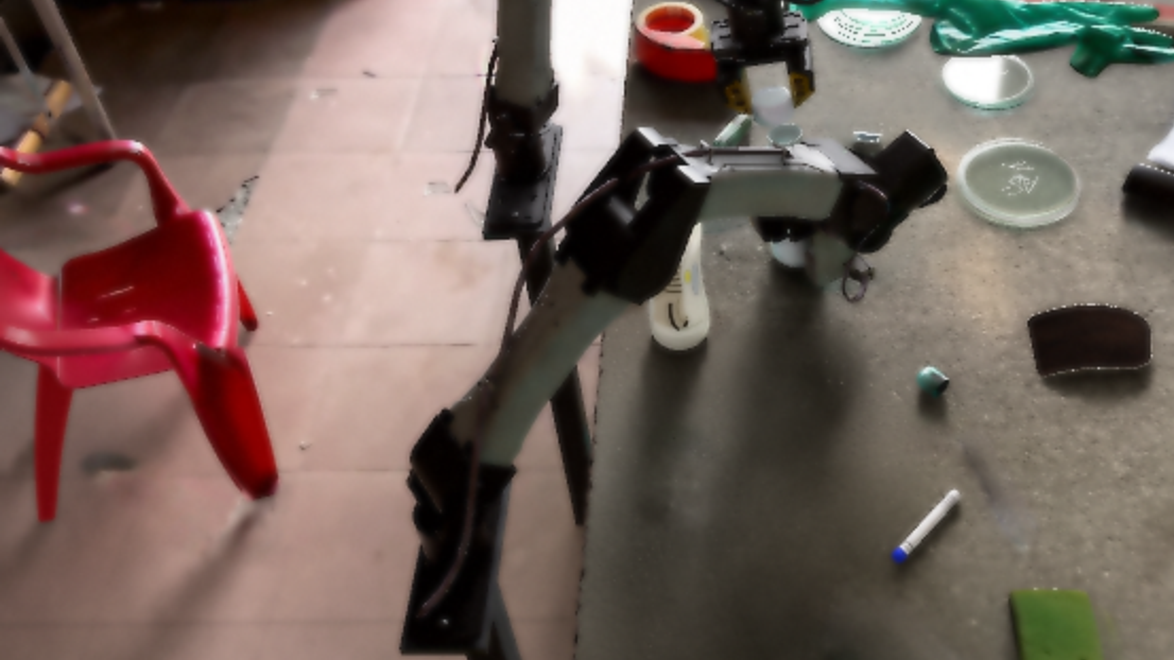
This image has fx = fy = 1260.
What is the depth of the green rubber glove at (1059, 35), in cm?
170.1
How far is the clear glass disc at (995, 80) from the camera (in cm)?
167.5
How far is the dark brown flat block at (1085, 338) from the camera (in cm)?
136.2
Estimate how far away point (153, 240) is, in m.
2.23
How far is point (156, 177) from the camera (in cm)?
220.3
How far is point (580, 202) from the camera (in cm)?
109.5
